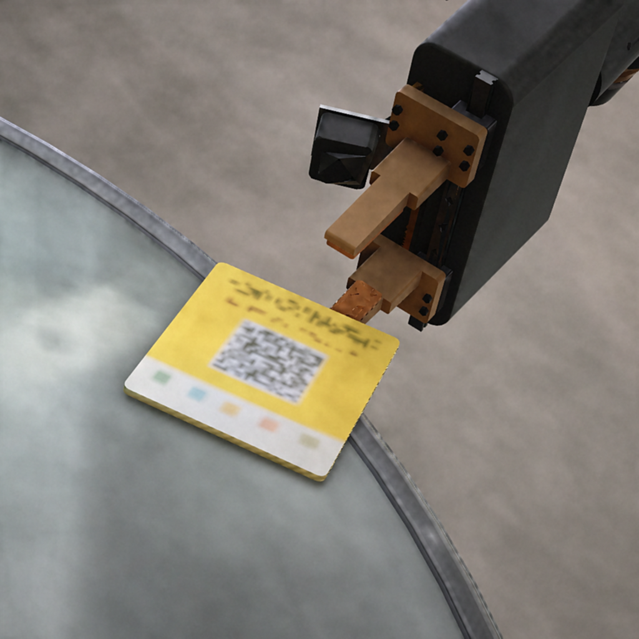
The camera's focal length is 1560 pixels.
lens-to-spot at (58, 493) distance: 50 centimetres
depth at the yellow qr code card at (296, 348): 58 centimetres
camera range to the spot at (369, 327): 60 centimetres
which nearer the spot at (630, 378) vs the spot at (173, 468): the spot at (173, 468)
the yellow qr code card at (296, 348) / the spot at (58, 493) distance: 12 centimetres
